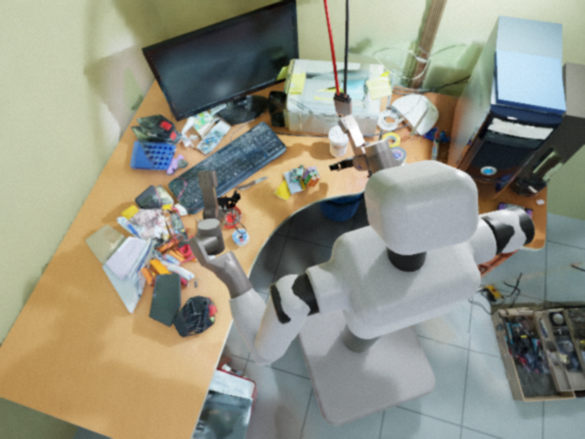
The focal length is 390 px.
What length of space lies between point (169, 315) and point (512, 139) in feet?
3.67

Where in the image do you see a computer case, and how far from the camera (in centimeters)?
(489, 128), 104.9 centimeters

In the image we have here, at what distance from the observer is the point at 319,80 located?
1457mm

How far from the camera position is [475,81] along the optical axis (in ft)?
4.16

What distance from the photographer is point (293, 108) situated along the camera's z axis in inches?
55.33

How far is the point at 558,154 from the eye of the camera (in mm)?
1146

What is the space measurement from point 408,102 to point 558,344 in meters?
1.25

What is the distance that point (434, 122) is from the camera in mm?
1484

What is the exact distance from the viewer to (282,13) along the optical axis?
50.91 inches

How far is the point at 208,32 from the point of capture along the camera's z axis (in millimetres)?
1237

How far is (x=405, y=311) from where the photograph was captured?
27.94 inches

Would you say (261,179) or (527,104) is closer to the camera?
(527,104)

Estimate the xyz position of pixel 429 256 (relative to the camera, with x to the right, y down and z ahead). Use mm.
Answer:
(260, 70, 735)

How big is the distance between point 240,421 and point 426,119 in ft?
4.33

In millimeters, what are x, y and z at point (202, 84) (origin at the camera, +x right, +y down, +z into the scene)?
(-326, -489, 1400)

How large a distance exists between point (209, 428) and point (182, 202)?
0.83 m

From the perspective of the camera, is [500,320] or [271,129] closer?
[271,129]

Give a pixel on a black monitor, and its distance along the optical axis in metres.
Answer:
[248, 48], 1.354 metres

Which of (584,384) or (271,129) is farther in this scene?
(584,384)
